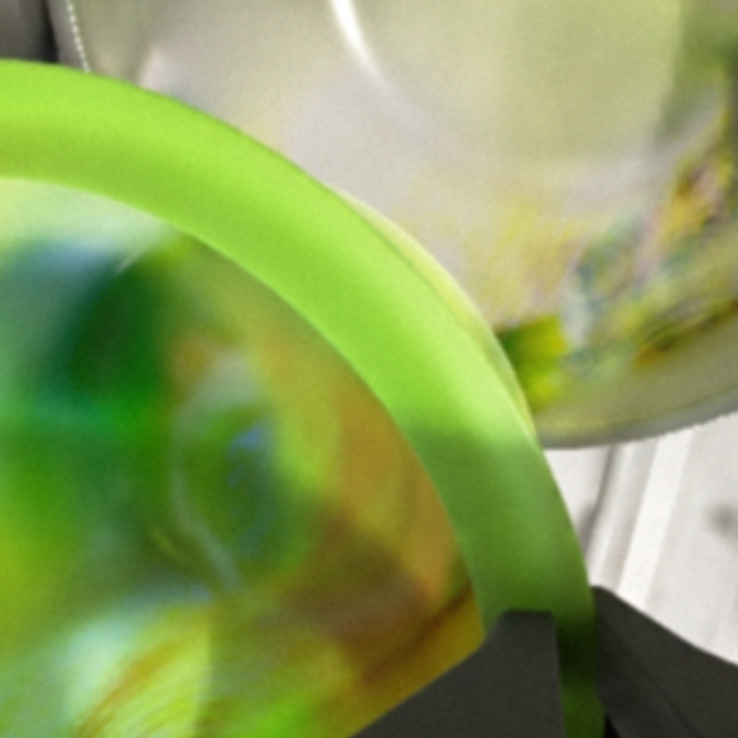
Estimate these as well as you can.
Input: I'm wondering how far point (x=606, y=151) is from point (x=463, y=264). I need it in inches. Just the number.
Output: 1.7
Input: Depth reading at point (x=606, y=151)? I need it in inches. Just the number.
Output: 10.4
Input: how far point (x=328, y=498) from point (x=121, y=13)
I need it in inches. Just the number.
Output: 4.5
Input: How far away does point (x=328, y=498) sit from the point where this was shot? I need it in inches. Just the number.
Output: 8.1
